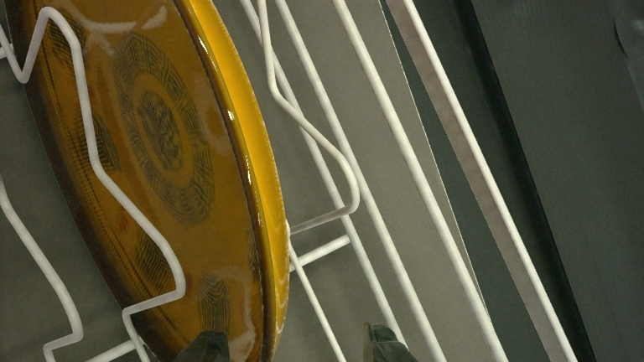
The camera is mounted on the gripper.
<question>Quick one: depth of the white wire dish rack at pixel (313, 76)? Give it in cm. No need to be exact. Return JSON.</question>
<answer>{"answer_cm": 21}</answer>
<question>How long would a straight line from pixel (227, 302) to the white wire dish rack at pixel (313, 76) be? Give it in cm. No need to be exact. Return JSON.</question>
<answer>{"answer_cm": 8}</answer>
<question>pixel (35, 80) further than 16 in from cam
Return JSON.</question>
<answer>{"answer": false}</answer>
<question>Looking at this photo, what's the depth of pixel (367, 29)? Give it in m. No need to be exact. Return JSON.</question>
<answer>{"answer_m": 0.28}</answer>
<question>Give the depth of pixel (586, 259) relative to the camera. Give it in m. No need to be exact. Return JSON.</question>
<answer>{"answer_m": 0.28}</answer>
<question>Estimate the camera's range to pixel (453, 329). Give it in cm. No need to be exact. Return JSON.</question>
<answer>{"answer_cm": 27}</answer>
